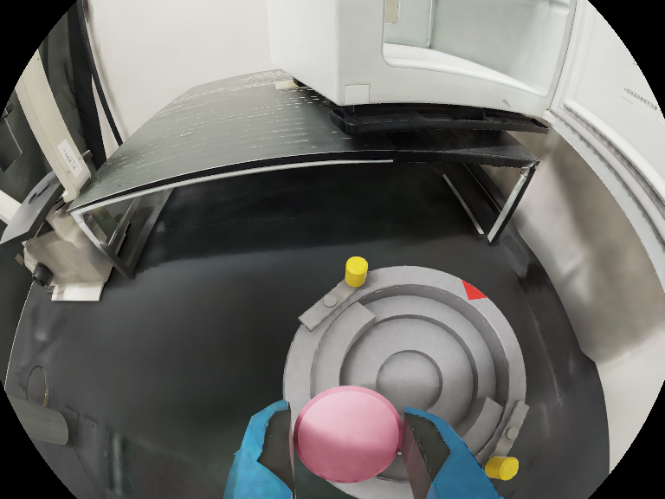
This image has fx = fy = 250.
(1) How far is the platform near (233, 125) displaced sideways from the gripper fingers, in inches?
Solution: Looks like 5.1 in left.
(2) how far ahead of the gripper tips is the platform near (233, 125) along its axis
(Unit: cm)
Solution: Looks like 11.6 cm.
